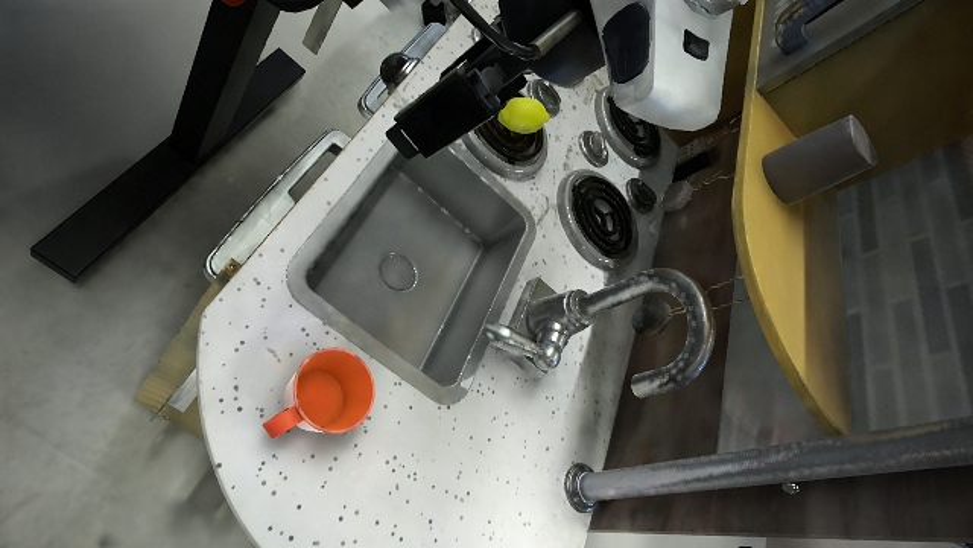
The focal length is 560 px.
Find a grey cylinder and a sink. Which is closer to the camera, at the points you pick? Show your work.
Grey cylinder: pixel (801, 162), depth ≈ 40.4 cm
Sink: pixel (455, 261), depth ≈ 62.9 cm
Compare the depths: 40.4 < 62.9
Closer: grey cylinder
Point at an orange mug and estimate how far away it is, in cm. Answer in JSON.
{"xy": [332, 381], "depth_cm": 42.1}
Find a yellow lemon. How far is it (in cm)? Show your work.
Location: (526, 113)
Opposite edges: (510, 129), (538, 102)
Apparent size = √((538 - 510)² + (129 - 102)²) = 39 px
Actual size ≈ 4.1 cm
Depth = focal length × actual size / apparent size = 560 × 4.1 / 39 = 58.9 cm
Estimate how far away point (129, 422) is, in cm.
80.9
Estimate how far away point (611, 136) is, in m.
0.77
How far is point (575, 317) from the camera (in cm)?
50.3
